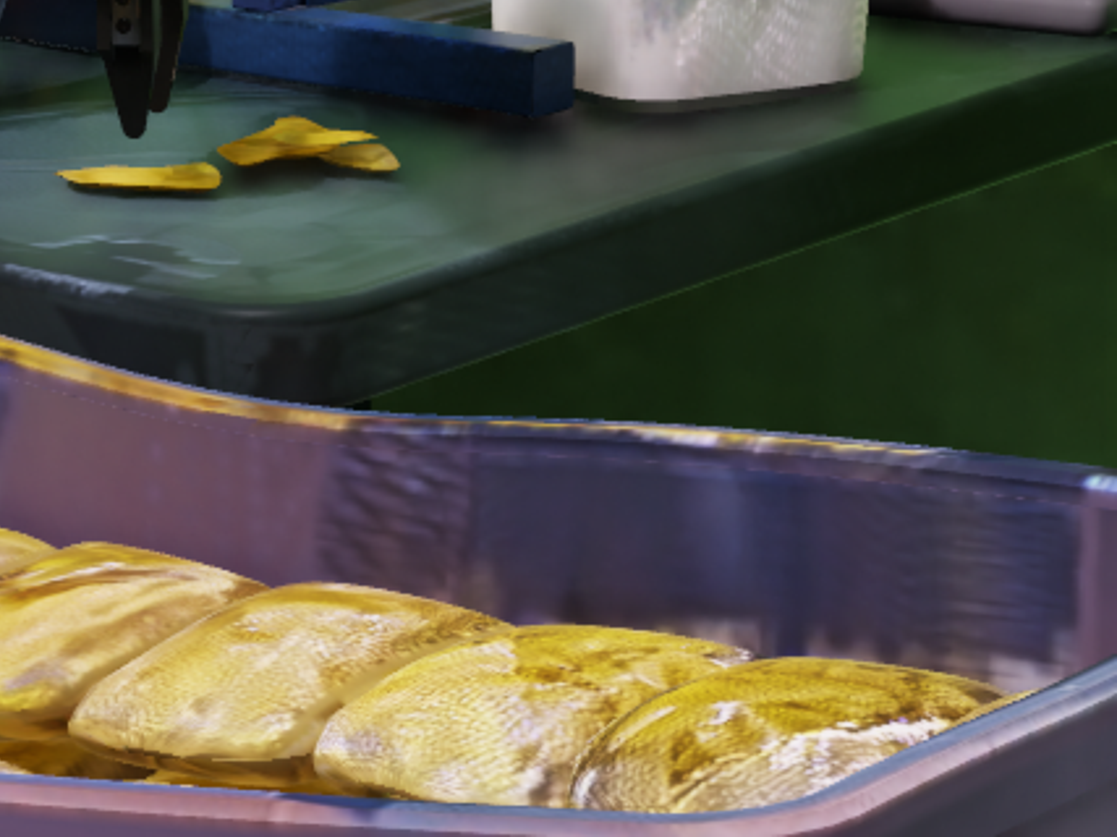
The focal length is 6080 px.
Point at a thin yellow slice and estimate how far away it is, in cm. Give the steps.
Location: (124, 176)
Edge pixels: (68, 177), (219, 177)
Span in the image = 219 - 68 = 151 px
Real span ~ 5.4 cm
Distance from the camera = focal length * real span / span in the image = 6080 * 5.4 / 151 = 217.4 cm
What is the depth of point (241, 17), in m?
2.35
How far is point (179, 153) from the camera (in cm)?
222.7
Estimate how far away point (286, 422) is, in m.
1.84
